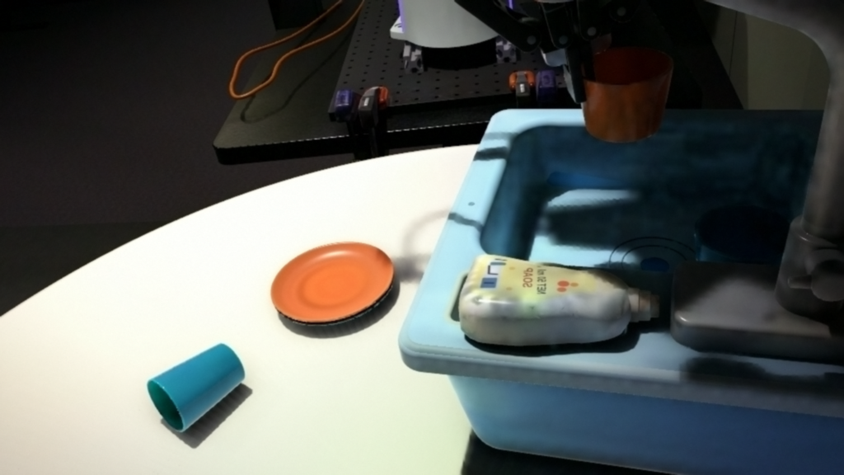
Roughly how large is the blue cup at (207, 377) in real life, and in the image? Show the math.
True size ≈ 6.3 cm
Edges: (158, 410), (238, 357)
Apparent size = sqrt((238 - 158)^2 + (410 - 357)^2) = 96 px
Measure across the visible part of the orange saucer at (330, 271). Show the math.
True size ≈ 9.7 cm
Edges: (271, 297), (393, 266)
Apparent size = sqrt((393 - 271)^2 + (297 - 266)^2) = 126 px
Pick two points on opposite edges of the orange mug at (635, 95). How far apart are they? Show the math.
True size ≈ 5.0 cm
Edges: (584, 85), (665, 102)
Apparent size = sqrt((665 - 584)^2 + (102 - 85)^2) = 83 px
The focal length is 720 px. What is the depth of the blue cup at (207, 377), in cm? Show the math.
Depth = focal length * true size / apparent size = 720 * 6.3 / 96 = 47.2 cm
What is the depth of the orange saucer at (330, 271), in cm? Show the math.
Depth = focal length * true size / apparent size = 720 * 9.7 / 126 = 55.4 cm
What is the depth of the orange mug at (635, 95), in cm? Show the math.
Depth = focal length * true size / apparent size = 720 * 5.0 / 83 = 43.4 cm
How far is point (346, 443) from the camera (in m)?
0.45
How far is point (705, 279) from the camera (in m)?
0.36
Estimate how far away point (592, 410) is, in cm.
36.7
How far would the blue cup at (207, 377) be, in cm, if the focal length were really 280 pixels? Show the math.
Depth = focal length * true size / apparent size = 280 * 6.3 / 96 = 18.4 cm
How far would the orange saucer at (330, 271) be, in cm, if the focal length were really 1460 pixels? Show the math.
Depth = focal length * true size / apparent size = 1460 * 9.7 / 126 = 112.4 cm
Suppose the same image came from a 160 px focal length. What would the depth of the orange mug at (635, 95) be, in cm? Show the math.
Depth = focal length * true size / apparent size = 160 * 5.0 / 83 = 9.6 cm
